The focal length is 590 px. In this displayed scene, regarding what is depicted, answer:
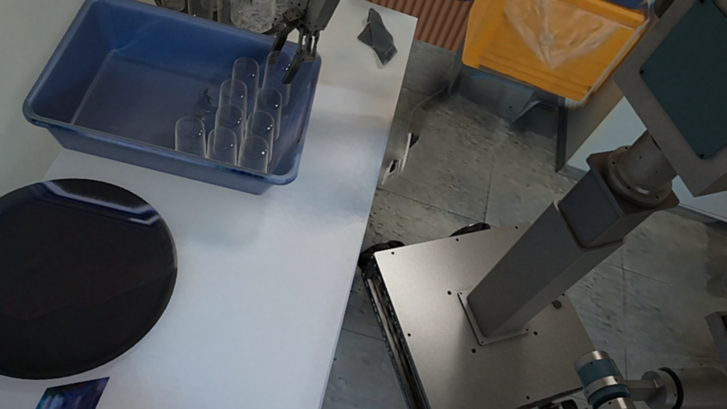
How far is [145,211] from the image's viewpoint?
114.6 cm

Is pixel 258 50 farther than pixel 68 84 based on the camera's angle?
Yes

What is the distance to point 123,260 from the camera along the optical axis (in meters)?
1.093

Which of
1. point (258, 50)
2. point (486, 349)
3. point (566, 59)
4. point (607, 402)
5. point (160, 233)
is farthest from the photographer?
point (566, 59)

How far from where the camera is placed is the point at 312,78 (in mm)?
1263

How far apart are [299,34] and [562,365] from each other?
123.7 cm

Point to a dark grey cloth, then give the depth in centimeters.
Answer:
(373, 33), 155.7 centimeters

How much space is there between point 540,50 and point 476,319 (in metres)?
1.142

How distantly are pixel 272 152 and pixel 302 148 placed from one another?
166 mm

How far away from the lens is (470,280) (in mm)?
1850

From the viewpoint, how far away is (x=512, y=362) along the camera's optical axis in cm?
173.3

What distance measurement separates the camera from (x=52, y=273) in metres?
1.052

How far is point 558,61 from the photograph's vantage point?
232.6cm

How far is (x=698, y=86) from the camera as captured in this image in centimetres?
94.0

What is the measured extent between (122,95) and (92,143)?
0.200m

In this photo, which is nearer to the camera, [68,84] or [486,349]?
[68,84]

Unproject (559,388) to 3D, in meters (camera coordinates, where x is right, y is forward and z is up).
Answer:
(0.569, 1.721, -0.536)

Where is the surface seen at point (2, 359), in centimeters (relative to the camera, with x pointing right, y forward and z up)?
(-58.6, 96.0, -25.2)
